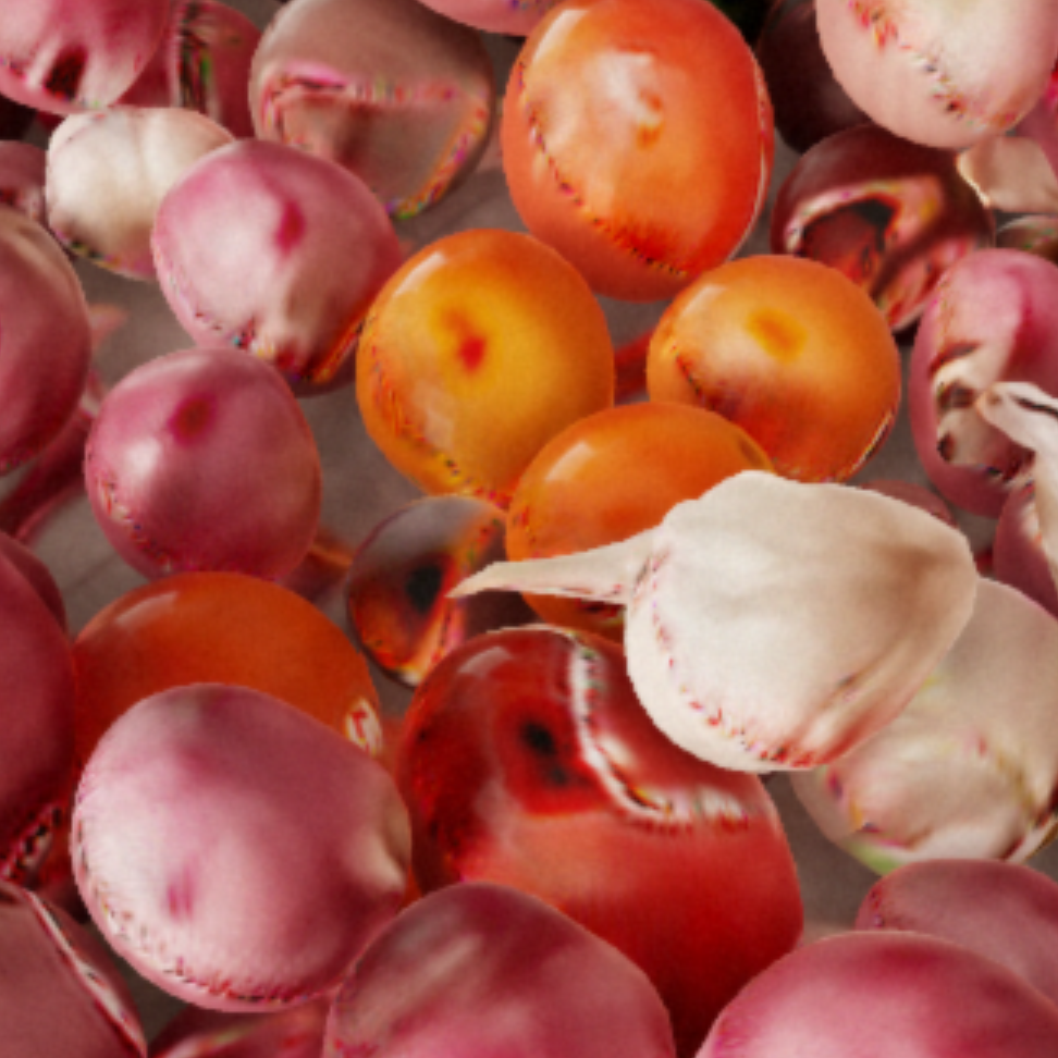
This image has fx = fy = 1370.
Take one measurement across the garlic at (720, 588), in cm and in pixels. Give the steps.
Real size ≈ 3.3 cm
Edges: (643, 708), (791, 480)
Apparent size = √((791 - 643)² + (708 - 480)²) = 272 px
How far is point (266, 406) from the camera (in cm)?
20.3
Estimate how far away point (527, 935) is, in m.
0.144
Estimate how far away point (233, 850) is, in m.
0.143
